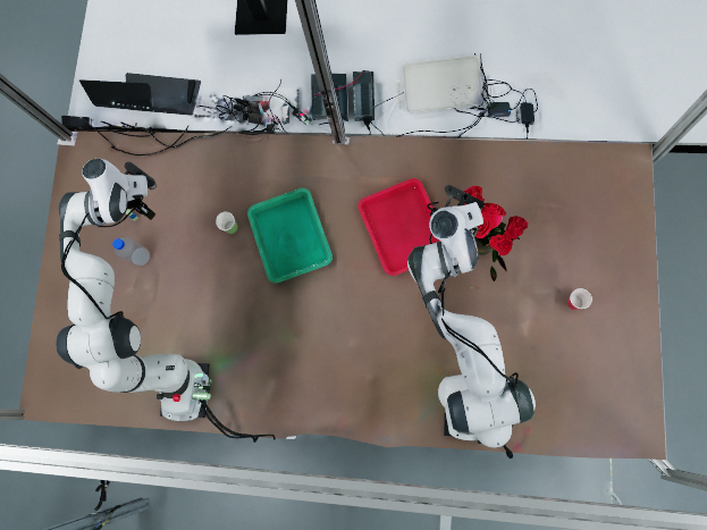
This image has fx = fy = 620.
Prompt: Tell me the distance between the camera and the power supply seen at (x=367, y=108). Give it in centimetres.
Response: It's roughly 247cm from the lens.

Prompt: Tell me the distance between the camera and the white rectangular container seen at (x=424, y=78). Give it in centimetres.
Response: It's roughly 252cm from the lens.

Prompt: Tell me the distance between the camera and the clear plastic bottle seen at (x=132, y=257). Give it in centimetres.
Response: It's roughly 232cm from the lens.

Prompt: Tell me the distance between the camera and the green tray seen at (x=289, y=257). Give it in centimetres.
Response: It's roughly 240cm from the lens.

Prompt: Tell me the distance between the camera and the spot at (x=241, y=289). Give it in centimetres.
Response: It's roughly 239cm from the lens.

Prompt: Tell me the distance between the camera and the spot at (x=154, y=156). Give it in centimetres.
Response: It's roughly 255cm from the lens.

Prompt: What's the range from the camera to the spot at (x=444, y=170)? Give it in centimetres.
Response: The camera is 243cm from the spot at (x=444, y=170).

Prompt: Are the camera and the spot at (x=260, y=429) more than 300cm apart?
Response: No

